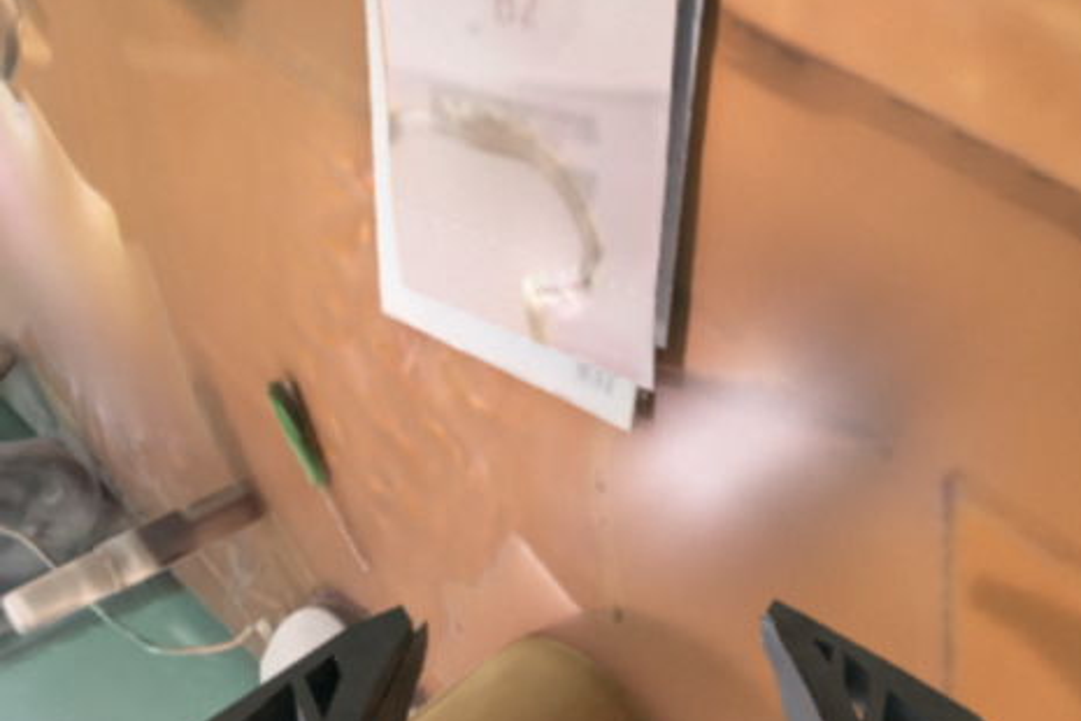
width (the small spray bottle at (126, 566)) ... 2.1 centimetres
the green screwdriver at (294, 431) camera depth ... 38.6 centimetres
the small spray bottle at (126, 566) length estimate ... 6.9 centimetres
